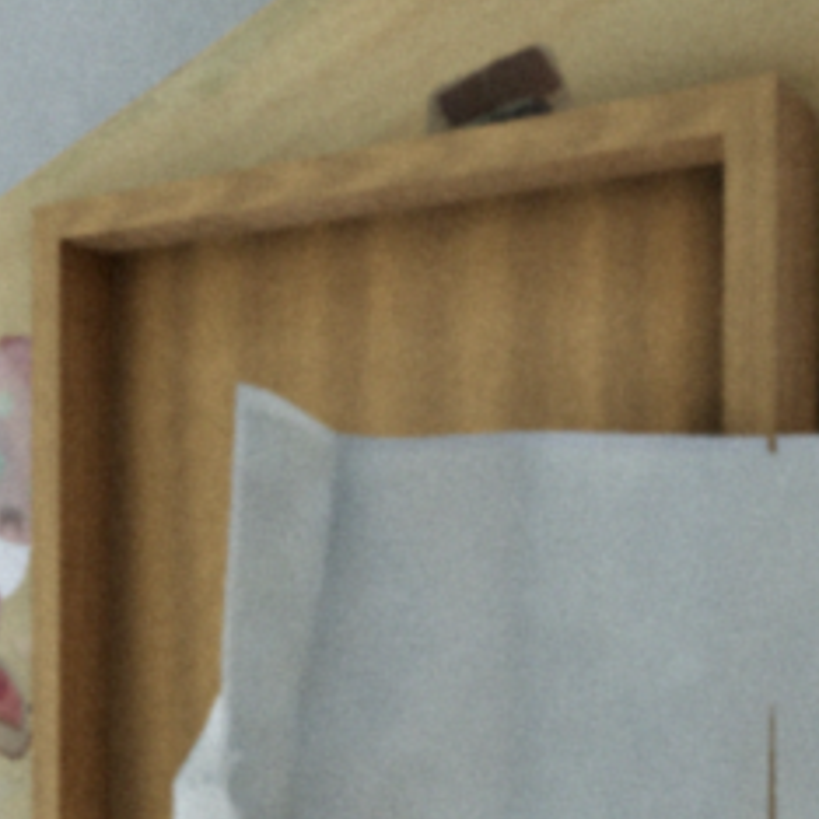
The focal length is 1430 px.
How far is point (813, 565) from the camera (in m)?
0.225
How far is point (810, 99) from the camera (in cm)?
24.5
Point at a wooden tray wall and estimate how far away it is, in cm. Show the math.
Location: (785, 211)
Edge pixels: (770, 73), (770, 450)
Apparent size = 450 - 73 = 377 px
True size ≈ 5.9 cm
Depth = focal length * true size / apparent size = 1430 * 5.9 / 377 = 22.4 cm
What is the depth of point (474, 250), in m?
0.272
